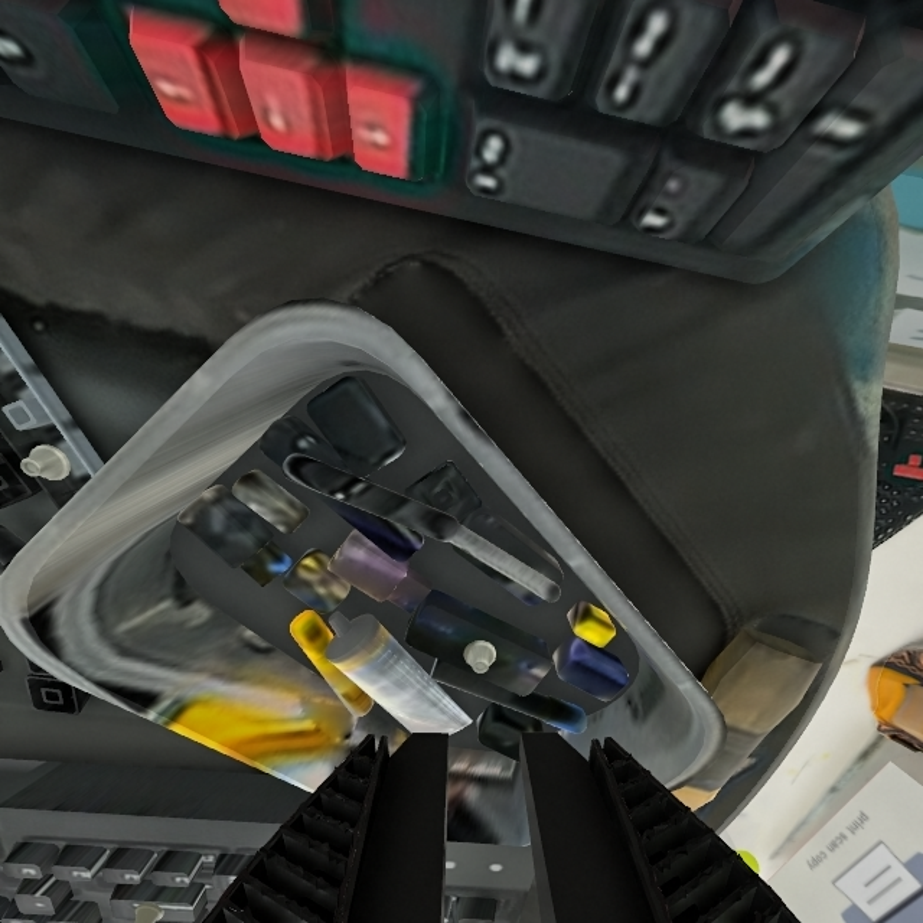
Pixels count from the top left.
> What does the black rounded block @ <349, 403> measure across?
roughly 1.8 centimeters
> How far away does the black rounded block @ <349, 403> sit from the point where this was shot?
Roughly 9.2 centimeters from the viewpoint.
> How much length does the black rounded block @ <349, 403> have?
Looks like 2.6 centimeters.
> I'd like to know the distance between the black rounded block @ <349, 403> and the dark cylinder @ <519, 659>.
10.0 centimeters
